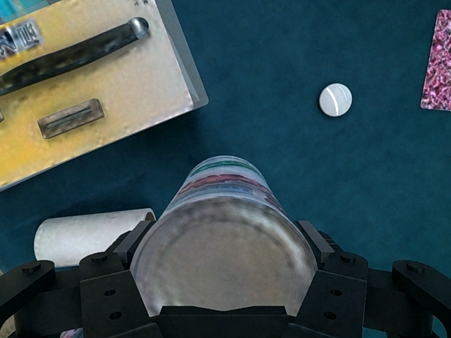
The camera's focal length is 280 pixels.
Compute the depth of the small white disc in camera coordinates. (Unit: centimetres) about 25.8 cm
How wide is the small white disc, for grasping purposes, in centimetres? about 3.0 cm
